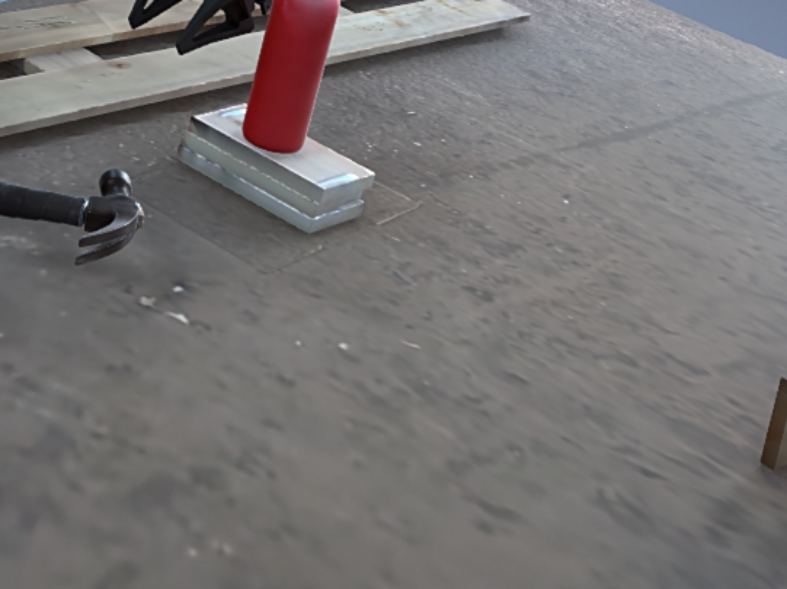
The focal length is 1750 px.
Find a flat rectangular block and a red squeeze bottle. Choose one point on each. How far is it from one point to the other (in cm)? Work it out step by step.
Flat rectangular block: pixel (282, 194), depth: about 150.5 cm
Red squeeze bottle: pixel (303, 47), depth: about 147.6 cm
Difference in the image plane: about 12.5 cm
Depth difference = 150.5 - 147.6 = 2.9 cm
Straight-line distance = sqrt(difference in the image plane^2 + depth difference^2) = sqrt(12.5^2 + 2.9^2) = 12.8 cm
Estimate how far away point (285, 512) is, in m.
1.12
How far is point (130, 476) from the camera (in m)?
1.12
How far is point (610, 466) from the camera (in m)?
1.26
